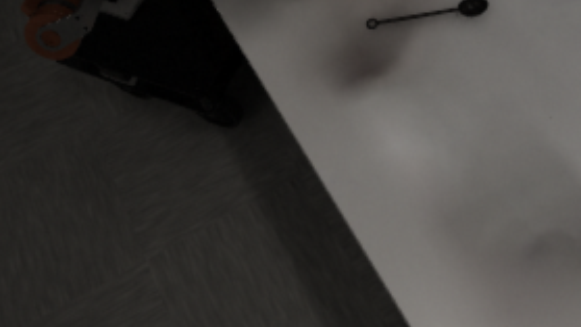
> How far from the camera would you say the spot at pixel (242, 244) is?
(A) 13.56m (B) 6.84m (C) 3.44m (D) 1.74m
D
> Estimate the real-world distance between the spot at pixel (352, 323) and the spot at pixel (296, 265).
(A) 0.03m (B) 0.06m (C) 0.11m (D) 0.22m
D
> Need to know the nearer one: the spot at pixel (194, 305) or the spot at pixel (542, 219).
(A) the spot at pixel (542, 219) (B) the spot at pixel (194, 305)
A
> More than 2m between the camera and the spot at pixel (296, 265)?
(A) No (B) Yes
A
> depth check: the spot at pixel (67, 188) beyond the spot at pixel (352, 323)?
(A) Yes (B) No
A
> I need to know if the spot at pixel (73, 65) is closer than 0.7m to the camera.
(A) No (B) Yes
A
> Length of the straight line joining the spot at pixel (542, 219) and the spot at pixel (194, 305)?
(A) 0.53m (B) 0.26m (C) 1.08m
C
